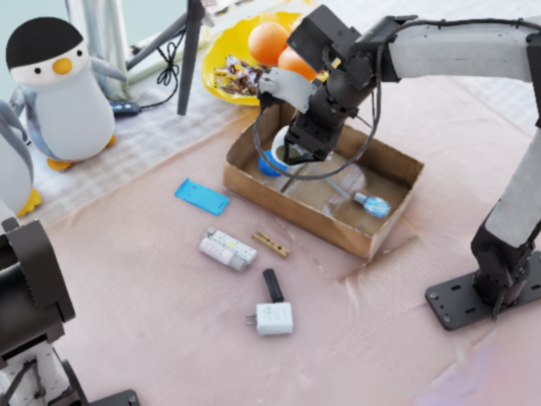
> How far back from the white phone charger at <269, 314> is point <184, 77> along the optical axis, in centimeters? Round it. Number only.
23
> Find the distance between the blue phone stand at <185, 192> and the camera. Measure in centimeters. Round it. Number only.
121
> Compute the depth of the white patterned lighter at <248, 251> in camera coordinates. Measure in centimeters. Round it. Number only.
113
